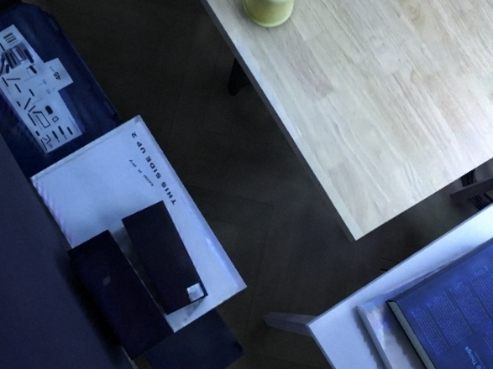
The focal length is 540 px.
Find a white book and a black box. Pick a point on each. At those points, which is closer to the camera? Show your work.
White book: pixel (395, 348), depth ~ 90.0 cm
Black box: pixel (162, 238), depth ~ 102.2 cm
Compare the depths: 90.0 < 102.2
Answer: white book
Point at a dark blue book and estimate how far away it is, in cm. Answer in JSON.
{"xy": [454, 312], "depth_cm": 86.5}
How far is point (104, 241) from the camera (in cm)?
94.0
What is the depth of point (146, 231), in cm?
102.1
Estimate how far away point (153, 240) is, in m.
1.021
